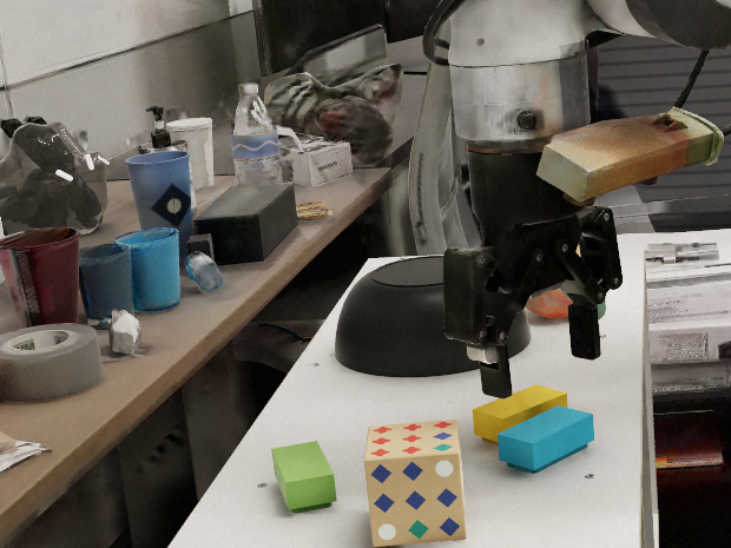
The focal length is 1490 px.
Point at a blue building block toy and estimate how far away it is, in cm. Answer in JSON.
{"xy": [531, 454], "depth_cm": 99.2}
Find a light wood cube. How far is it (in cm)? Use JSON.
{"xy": [433, 483], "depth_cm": 90.1}
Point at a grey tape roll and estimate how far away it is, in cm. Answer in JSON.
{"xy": [63, 348], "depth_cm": 149.0}
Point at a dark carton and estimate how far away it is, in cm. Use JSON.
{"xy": [272, 216], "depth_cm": 201.7}
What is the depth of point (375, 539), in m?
0.910
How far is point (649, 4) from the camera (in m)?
0.875
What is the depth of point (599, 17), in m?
0.957
